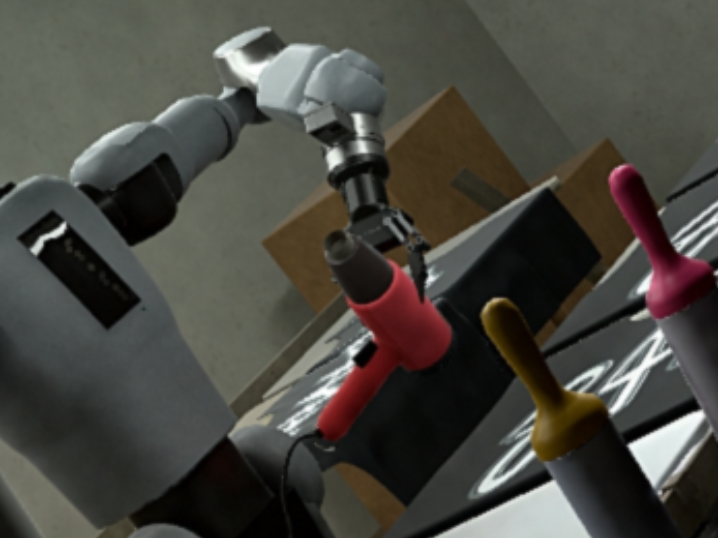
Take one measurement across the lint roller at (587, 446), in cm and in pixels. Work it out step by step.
Real size ≈ 6.4 cm
Endpoints: (549, 471), (616, 428)
Size in the image = √((616 - 549)² + (471 - 428)²) = 80 px
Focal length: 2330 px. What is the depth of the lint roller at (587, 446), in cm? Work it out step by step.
Distance from the camera = focal length × real size / size in the image = 2330 × 6.4 / 80 = 186.4 cm
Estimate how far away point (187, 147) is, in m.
2.881
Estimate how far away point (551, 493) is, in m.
2.350
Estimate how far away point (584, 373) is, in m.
2.710
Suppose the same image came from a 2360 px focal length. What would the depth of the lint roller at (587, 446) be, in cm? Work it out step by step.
Distance from the camera = focal length × real size / size in the image = 2360 × 6.4 / 80 = 188.8 cm
